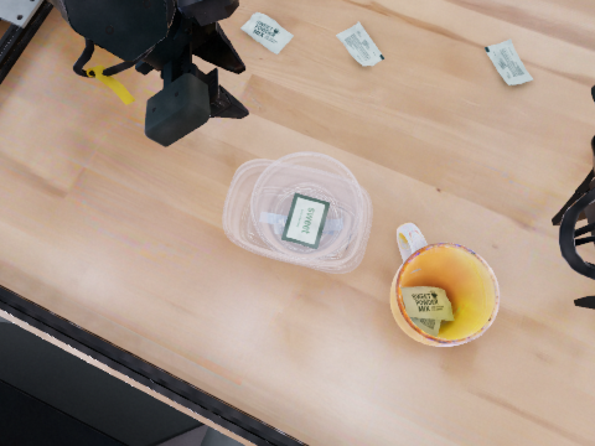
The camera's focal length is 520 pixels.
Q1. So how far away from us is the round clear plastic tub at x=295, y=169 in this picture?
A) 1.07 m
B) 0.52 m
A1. B)

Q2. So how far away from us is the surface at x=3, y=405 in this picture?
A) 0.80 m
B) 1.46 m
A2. A)

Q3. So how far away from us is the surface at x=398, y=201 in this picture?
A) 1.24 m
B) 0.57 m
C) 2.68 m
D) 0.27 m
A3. B)

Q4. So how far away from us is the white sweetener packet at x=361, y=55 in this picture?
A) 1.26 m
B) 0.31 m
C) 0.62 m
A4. C)

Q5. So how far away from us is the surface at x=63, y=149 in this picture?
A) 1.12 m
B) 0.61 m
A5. B)

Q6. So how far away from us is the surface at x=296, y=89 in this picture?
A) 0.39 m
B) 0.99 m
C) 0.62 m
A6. C)

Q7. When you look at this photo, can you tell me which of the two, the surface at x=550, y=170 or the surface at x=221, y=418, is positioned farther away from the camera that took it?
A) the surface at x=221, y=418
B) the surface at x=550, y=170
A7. B)

